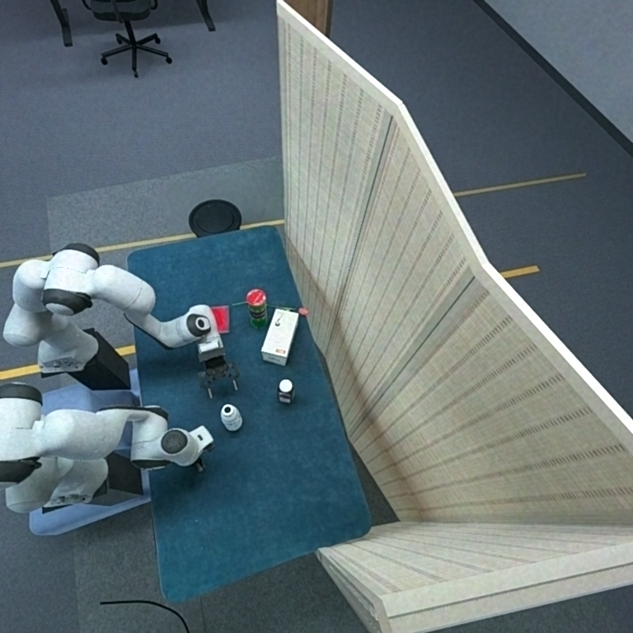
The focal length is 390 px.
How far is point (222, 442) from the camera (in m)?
1.47
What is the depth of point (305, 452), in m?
1.48
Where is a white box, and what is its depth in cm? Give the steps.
Pixel: (275, 342)
Edge pixels: (272, 361), (287, 311)
Apparent size = √((287 - 272)² + (361 - 311)²) = 52 px
Real size ≈ 21.9 cm
Depth = focal length × real size / apparent size = 390 × 21.9 / 52 = 164.2 cm
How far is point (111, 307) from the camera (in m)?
2.53
